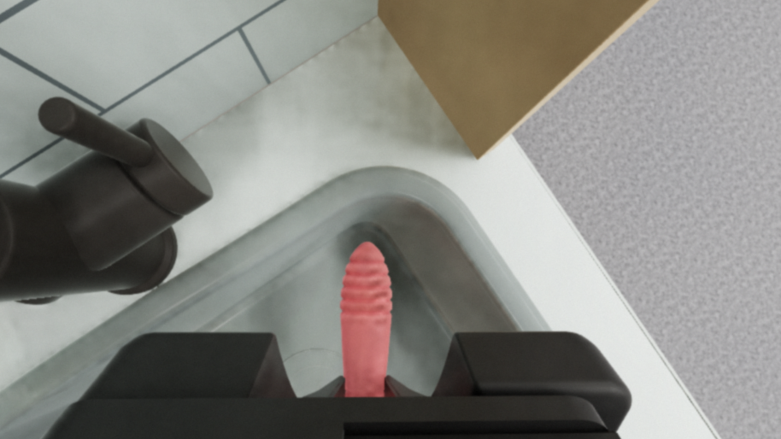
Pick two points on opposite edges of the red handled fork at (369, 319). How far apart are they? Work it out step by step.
Actual size ≈ 2.1 cm
Edges: (340, 319), (391, 319)
Apparent size = 391 - 340 = 51 px
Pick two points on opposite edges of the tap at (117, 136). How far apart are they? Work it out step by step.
Actual size ≈ 4.5 cm
Edges: (56, 96), (212, 198)
Apparent size = sqrt((212 - 56)^2 + (198 - 96)^2) = 186 px
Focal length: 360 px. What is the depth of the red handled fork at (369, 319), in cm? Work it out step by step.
Distance = focal length * actual size / apparent size = 360 * 2.1 / 51 = 14.8 cm
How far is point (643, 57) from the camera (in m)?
0.828
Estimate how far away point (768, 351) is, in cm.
81.2
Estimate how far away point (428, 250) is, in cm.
17.5
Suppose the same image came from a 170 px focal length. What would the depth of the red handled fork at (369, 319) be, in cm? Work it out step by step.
Distance = focal length * actual size / apparent size = 170 * 2.1 / 51 = 7.0 cm
